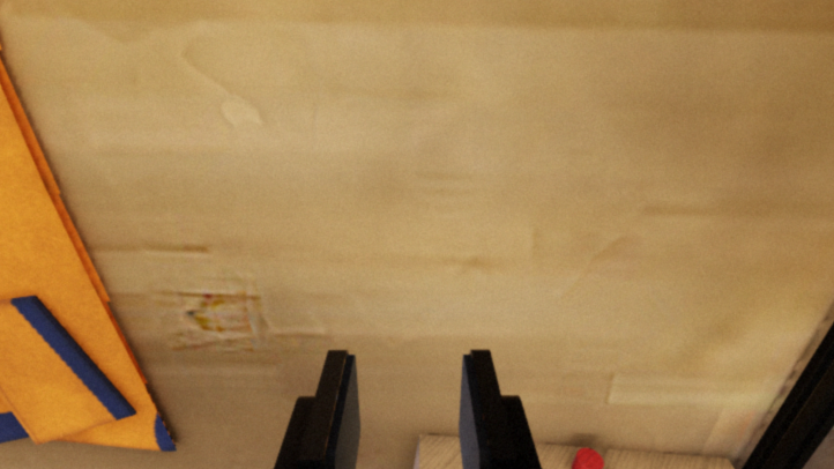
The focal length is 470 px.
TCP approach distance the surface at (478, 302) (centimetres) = 12.9
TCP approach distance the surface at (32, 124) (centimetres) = 12.1
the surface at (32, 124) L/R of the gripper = left
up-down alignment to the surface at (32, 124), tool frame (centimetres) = up 5.6
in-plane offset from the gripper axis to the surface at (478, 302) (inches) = right 1.5 / down 1.7
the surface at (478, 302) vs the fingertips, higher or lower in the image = higher
